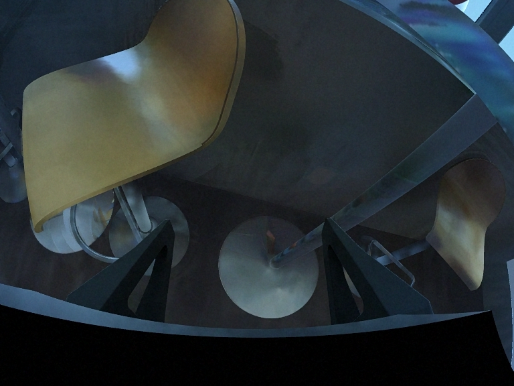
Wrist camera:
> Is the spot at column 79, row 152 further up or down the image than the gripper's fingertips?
Up.
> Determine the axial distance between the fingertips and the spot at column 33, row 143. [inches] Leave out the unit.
6.8
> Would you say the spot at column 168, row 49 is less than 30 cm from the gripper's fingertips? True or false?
False.
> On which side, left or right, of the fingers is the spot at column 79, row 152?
left
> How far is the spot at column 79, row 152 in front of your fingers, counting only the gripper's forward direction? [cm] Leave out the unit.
17.5
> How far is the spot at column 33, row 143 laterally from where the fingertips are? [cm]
36.4 left
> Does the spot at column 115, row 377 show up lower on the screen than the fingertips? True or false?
True.
